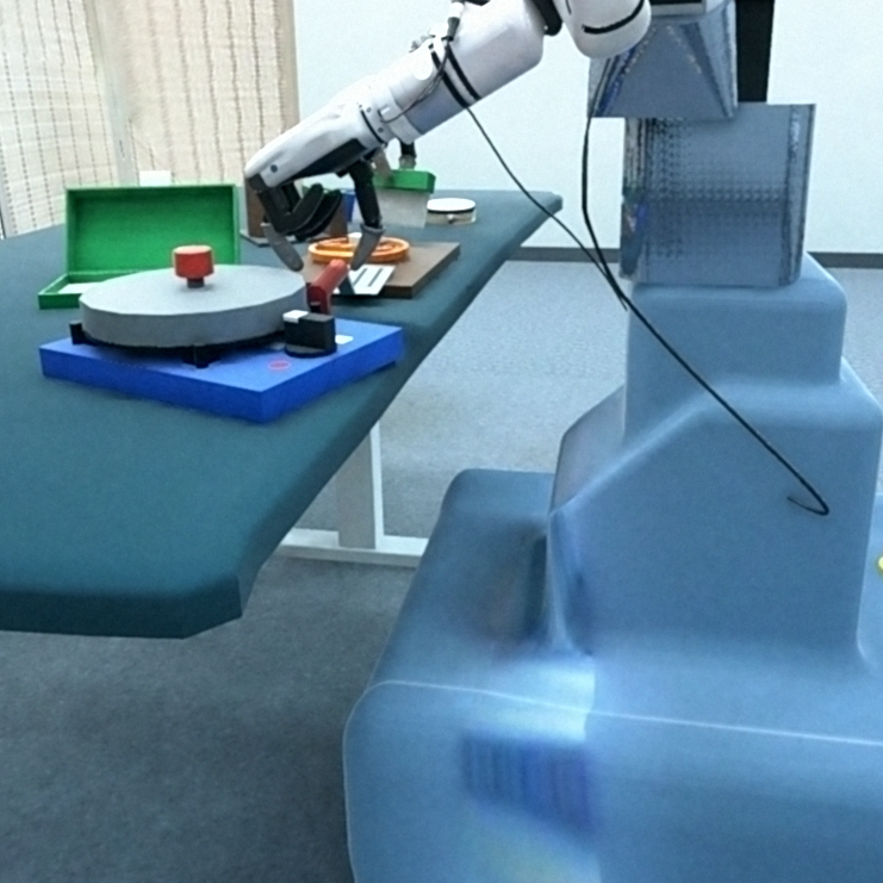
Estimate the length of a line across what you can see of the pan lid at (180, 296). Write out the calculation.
True span ≈ 15.4 cm
Opposite edges: (80, 304), (306, 287)
Span in pixels = sqrt((306 - 80)^2 + (304 - 287)^2) = 227 px
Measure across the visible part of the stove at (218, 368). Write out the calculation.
True span ≈ 23.9 cm
Opposite edges: (65, 380), (402, 354)
Span in pixels = sqrt((402 - 65)^2 + (380 - 354)^2) = 338 px
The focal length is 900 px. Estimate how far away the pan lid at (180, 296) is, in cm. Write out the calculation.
Depth = focal length * true span / span in pixels = 900 * 15.4 / 227 = 61.1 cm
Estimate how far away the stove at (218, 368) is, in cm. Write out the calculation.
Depth = focal length * true span / span in pixels = 900 * 23.9 / 338 = 63.6 cm
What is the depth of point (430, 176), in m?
1.026
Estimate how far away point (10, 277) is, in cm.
98.9
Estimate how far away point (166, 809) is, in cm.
121.4
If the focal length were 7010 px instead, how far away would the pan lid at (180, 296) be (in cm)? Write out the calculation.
Depth = focal length * true span / span in pixels = 7010 * 15.4 / 227 = 475.6 cm
